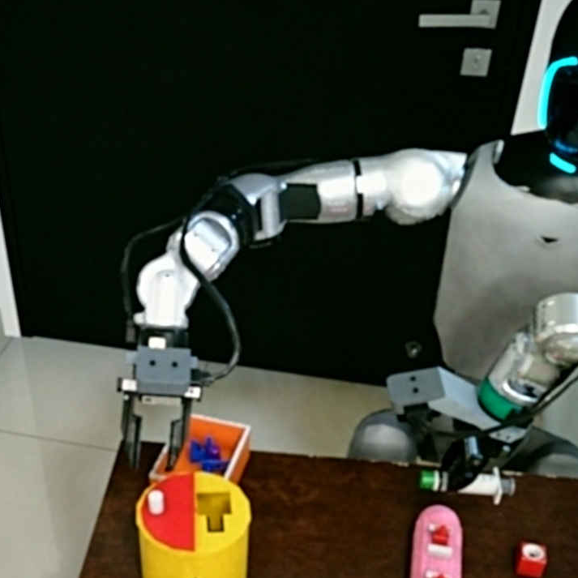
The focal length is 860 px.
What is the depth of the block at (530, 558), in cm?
91.4
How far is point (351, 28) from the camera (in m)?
1.82
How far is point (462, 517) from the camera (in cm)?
101.1
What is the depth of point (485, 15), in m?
1.69
